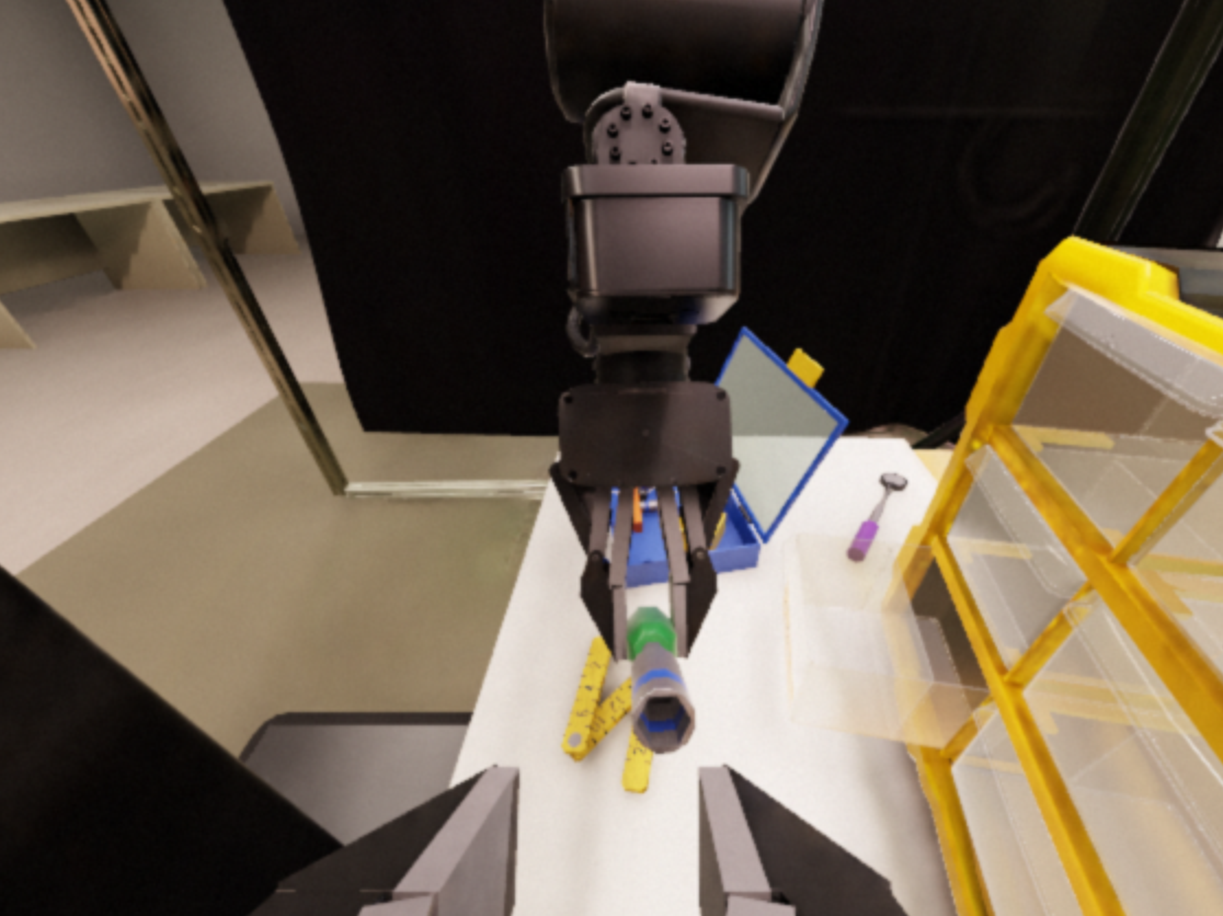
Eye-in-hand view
Measure the ruler at (581, 735) to the socket at (669, 713), straight line.
Answer:
Around 0.210 meters.
How wide is the socket at (669, 713), for grasping purposes?
Answer:
About 0.019 meters across.
